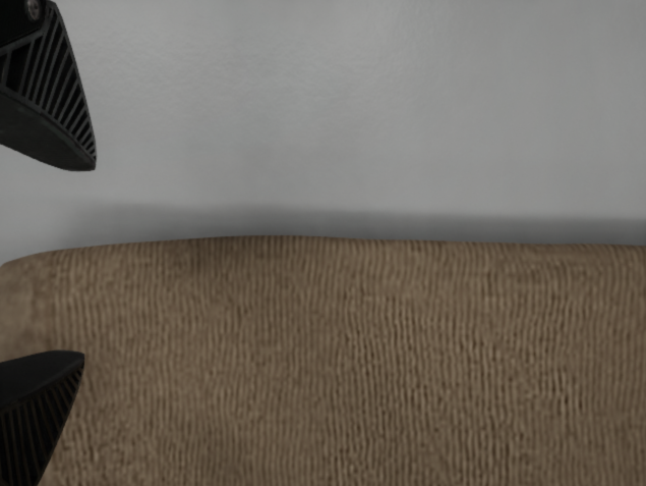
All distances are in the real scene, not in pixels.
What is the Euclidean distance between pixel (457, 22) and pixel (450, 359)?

about 11.4 cm

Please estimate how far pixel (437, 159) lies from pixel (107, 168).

about 11.8 cm

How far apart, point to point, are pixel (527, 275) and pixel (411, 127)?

about 6.4 cm

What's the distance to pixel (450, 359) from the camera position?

about 22.2 cm

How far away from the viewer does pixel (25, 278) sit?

about 21.8 cm

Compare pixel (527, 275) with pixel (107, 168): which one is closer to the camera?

pixel (527, 275)

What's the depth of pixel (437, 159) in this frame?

about 23.7 cm

